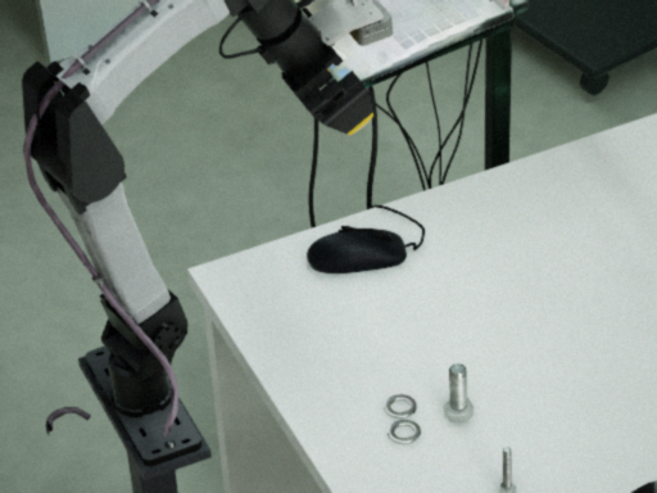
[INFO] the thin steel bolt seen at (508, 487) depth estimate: 8.9 ft
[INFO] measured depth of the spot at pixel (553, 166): 10.3 ft
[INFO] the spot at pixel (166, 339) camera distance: 9.0 ft
